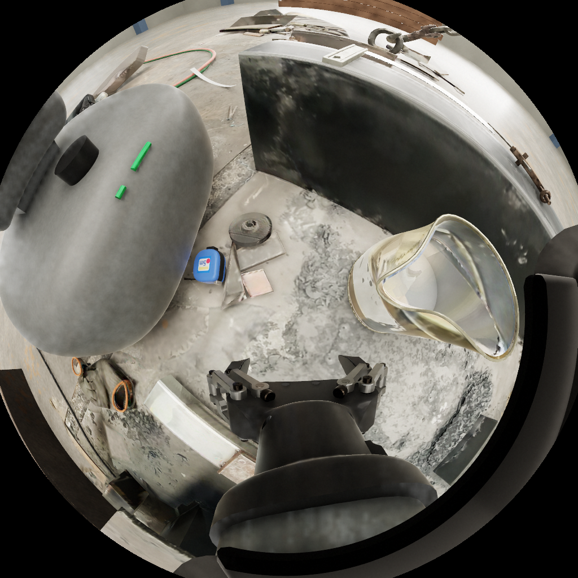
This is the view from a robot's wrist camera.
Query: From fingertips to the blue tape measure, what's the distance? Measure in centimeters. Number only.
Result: 21.6
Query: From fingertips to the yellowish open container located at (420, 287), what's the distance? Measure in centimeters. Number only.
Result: 24.3
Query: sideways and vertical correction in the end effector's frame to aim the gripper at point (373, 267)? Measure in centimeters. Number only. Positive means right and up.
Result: 10.3, 10.4
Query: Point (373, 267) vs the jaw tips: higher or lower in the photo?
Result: higher
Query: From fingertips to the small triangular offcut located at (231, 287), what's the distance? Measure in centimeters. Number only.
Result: 18.1
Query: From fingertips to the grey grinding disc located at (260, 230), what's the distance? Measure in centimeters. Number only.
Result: 24.2
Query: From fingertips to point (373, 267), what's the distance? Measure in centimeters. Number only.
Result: 14.8
